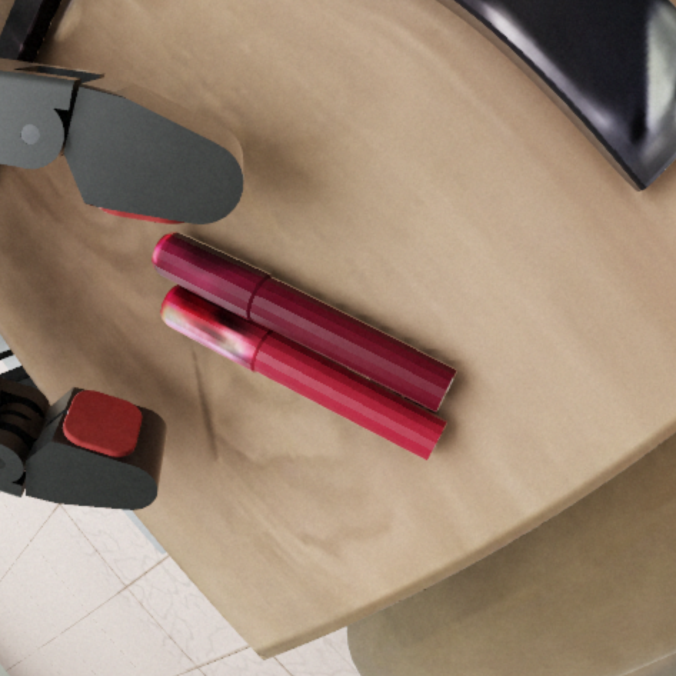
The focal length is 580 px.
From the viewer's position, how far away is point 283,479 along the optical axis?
262mm

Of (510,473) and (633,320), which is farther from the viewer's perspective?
(510,473)

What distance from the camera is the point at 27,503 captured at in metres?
1.72

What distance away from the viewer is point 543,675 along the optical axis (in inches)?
16.50

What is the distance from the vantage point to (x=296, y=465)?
0.26 meters

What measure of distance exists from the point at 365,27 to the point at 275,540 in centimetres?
23.3

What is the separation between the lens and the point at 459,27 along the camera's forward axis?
7.04 inches

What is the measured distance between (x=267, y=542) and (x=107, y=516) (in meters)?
1.47

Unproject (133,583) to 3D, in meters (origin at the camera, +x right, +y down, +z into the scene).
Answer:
(-0.601, 0.761, 1.583)

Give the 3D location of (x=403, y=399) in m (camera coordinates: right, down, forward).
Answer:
(0.025, 0.023, 0.218)

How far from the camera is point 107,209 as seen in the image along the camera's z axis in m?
0.16

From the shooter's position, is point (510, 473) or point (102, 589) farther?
point (102, 589)

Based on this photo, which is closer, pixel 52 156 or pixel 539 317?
pixel 52 156

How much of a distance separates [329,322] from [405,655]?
1.248ft

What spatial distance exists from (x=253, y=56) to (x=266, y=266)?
0.09 meters

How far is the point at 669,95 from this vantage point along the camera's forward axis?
137 millimetres

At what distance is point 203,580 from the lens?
0.31 metres
